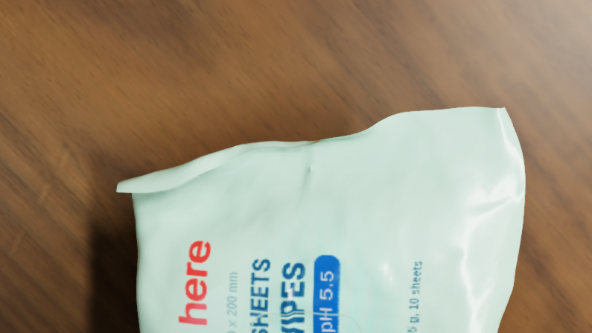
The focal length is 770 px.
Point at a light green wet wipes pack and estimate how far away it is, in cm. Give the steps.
Position in the image: (389, 321)
Endpoints: (136, 277), (514, 277)
Apparent span = 514 − 136 = 378 px
Real span ≈ 7.6 cm
Depth = focal length × real span / apparent span = 770 × 7.6 / 378 = 15.5 cm
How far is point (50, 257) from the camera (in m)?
0.225
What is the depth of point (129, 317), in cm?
22.8
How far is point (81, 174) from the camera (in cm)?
21.9
